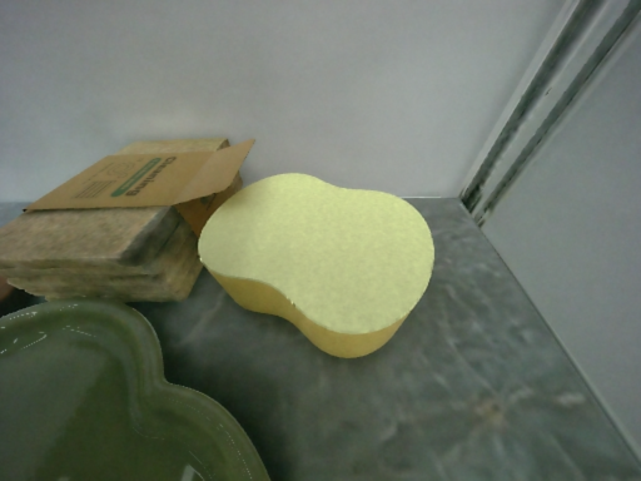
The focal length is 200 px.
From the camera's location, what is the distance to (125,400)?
0.336 feet

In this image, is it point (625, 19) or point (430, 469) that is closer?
point (430, 469)

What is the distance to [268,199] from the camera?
139 mm

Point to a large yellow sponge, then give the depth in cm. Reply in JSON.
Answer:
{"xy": [379, 268], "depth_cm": 9.8}

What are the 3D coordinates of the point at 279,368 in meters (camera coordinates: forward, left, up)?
(0.112, 0.023, -0.072)

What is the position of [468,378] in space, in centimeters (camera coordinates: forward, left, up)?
(10.5, -7.8, -7.3)

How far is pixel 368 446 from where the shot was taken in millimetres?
91

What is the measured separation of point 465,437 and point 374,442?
41mm

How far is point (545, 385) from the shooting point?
0.334 ft

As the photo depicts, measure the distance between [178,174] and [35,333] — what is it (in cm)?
13.1

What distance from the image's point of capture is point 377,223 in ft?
0.388

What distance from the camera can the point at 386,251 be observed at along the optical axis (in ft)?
0.344

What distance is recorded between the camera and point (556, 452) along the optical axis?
0.087 metres

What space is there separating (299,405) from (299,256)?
7.5cm

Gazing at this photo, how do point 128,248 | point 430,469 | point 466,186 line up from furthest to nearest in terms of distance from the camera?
point 466,186, point 128,248, point 430,469

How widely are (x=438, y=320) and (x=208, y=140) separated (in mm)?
248

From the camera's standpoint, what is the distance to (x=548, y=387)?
0.101 metres

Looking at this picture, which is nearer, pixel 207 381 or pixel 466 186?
pixel 207 381
